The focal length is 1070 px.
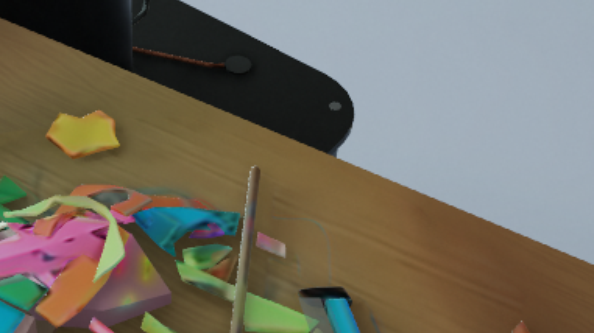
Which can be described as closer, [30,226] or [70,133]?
[30,226]

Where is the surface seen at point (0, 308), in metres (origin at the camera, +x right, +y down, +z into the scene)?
(-0.133, 0.064, 0.477)

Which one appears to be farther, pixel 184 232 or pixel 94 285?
pixel 184 232

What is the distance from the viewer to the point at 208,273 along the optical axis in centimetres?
51.8

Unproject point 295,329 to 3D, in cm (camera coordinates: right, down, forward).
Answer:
(-0.1, 7.6, 50.0)

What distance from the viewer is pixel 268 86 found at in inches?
43.34

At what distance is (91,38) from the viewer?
0.907 meters

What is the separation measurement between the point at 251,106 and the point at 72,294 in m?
0.609

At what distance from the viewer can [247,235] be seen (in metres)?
0.529

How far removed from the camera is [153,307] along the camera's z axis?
0.501m

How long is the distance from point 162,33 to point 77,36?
25.6 cm

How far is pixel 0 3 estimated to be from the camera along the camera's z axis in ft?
2.816

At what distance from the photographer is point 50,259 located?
1.620 ft

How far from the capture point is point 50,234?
50.6 cm

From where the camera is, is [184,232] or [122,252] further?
[184,232]

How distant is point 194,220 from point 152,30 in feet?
2.116

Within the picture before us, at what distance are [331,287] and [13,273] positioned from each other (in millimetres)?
150
